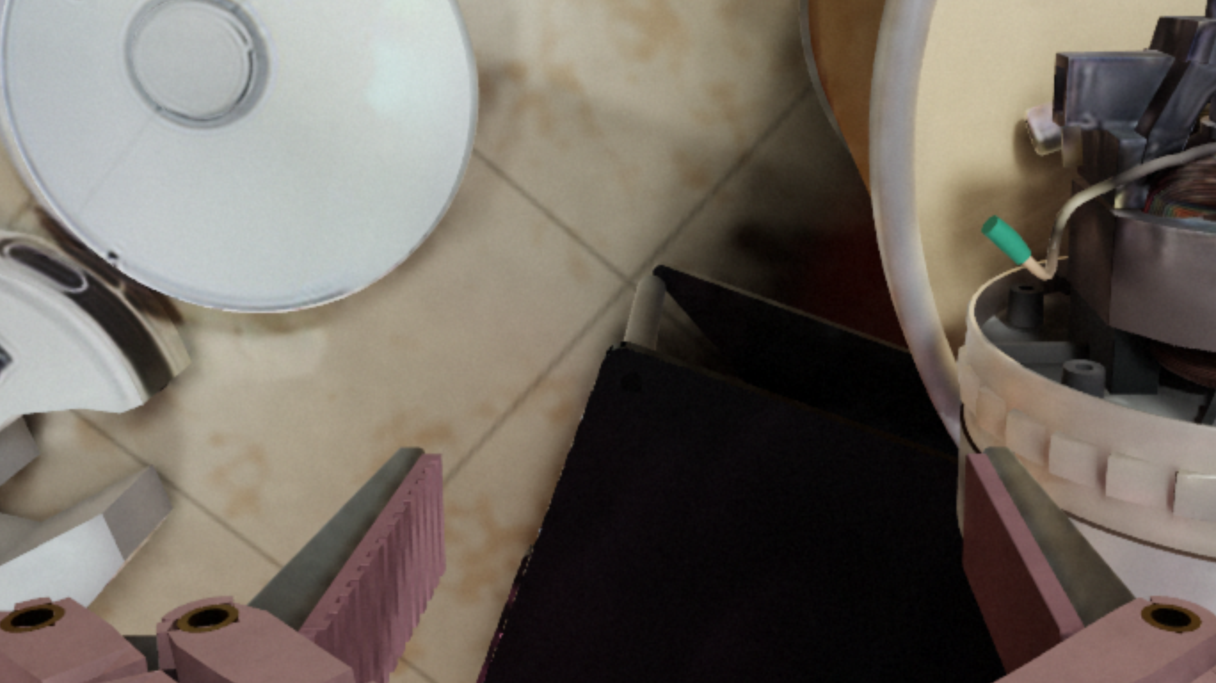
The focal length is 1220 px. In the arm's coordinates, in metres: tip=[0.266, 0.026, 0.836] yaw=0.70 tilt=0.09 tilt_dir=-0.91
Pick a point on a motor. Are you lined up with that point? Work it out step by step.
Motor: at (1213, 360)
Going straight down, the gripper lands at: (730, 21)
Offset right in the picture ~ 0.120 m
Offset up in the picture ~ -0.012 m
Picture right, in the arm's axes = (cos(yaw), sin(yaw)) = (cos(0.70), sin(0.70)) = (0.765, 0.644)
Picture up, in the arm's axes = (-sin(yaw), cos(yaw)) = (-0.644, 0.765)
Move = offset right * picture right + offset up * picture up = 0.120 * (0.765, 0.644) + (-0.012) * (-0.644, 0.765) = (0.100, 0.068) m
New position = tip + move = (0.266, 0.026) + (0.100, 0.068) = (0.366, 0.094) m
Length of the move = sqrt(0.100**2 + 0.068**2) = 0.121 m
Lined up (within 0.02 m)? 0.121 >= 0.02, so no
